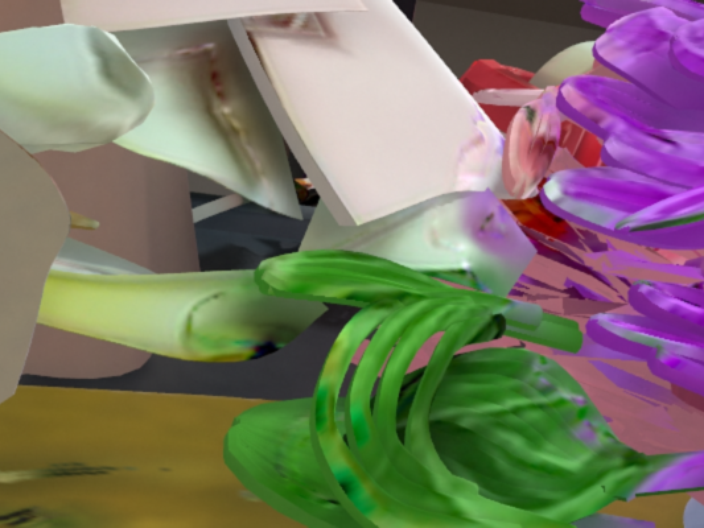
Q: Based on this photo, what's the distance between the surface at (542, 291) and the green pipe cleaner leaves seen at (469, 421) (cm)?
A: 9.9
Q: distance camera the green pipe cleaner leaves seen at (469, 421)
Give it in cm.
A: 48.8
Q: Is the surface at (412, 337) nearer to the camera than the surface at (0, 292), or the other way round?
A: surface at (0, 292)
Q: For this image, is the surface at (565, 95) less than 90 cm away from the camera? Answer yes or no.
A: yes
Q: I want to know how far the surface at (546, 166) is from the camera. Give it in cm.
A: 54.5
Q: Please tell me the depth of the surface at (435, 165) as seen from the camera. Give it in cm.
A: 54.4
